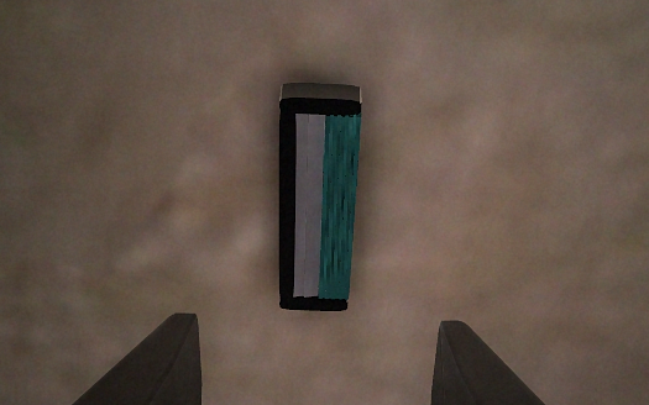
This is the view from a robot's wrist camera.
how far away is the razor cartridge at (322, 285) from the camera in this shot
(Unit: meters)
0.144 m

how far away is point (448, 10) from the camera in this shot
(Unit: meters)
0.119 m

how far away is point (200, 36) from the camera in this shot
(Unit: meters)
0.122 m

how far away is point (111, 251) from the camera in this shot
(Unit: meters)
0.146 m

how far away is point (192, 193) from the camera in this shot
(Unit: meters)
0.139 m

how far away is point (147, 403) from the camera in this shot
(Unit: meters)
0.085 m

